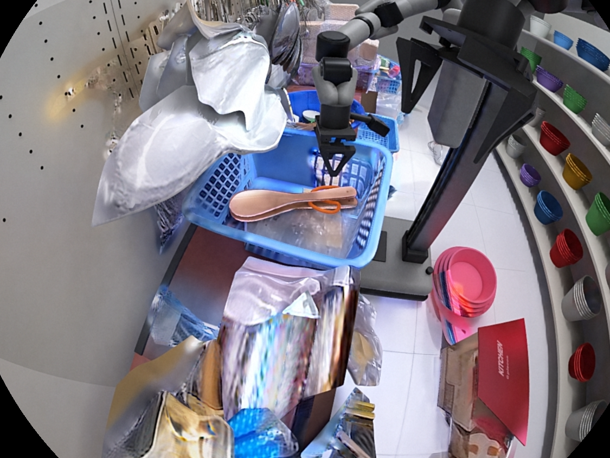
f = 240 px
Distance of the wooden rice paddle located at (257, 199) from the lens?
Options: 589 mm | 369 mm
589 mm
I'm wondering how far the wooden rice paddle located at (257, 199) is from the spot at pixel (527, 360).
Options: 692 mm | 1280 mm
1280 mm
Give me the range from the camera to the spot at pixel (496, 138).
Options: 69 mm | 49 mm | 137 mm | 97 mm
137 mm
